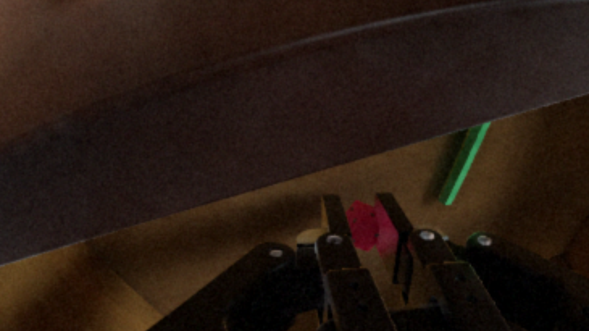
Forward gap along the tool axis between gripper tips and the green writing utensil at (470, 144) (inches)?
0.2 inches along the approach axis.

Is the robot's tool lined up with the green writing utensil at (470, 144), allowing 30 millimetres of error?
Nope

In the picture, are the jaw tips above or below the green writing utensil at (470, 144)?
In the picture, the jaw tips are below the green writing utensil at (470, 144).

